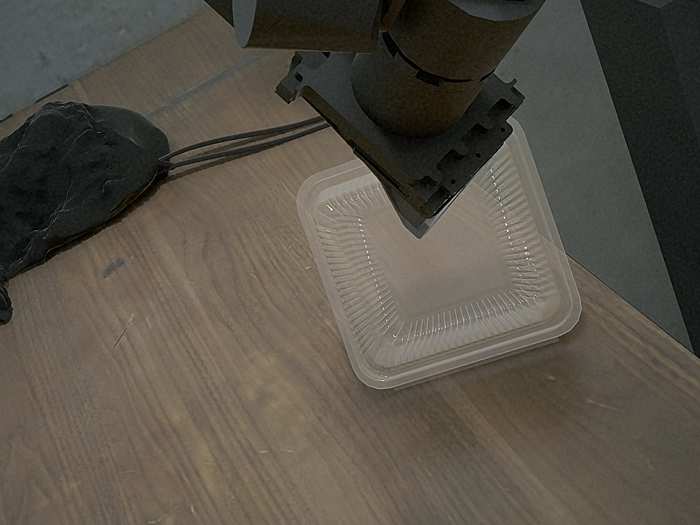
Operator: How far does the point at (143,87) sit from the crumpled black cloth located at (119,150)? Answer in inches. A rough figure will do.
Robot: 10
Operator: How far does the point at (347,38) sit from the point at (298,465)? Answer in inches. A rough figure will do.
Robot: 12
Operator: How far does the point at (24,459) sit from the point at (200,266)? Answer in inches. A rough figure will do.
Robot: 8
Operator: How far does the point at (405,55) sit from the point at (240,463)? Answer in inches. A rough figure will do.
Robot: 12
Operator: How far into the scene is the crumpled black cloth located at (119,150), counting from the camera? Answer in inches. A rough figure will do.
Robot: 42
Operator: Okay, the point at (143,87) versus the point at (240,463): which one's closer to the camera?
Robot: point at (240,463)
